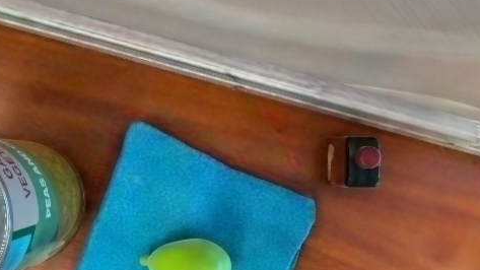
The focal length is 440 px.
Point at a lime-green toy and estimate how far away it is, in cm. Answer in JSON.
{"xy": [201, 269], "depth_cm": 19.4}
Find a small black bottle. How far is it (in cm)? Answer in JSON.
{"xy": [345, 146], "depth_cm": 19.3}
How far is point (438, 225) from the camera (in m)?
0.233
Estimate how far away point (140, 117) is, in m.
0.235
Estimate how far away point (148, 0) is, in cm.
15.4
